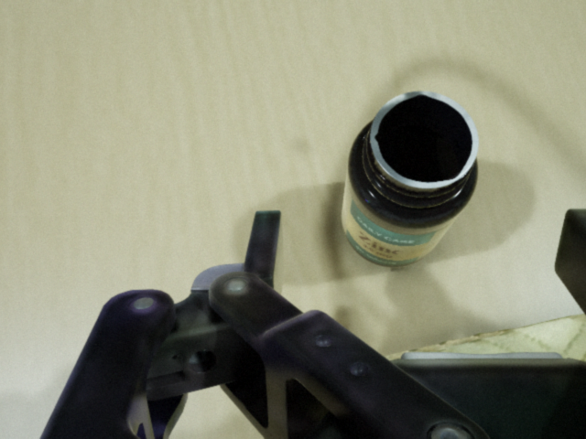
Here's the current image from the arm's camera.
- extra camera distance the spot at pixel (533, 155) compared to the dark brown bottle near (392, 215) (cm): 8
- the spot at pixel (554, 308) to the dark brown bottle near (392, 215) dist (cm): 11
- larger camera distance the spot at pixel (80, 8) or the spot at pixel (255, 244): spot at pixel (80, 8)
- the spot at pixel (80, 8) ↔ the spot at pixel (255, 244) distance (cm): 23
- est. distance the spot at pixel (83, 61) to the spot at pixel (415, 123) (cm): 19
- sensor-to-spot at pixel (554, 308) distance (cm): 24
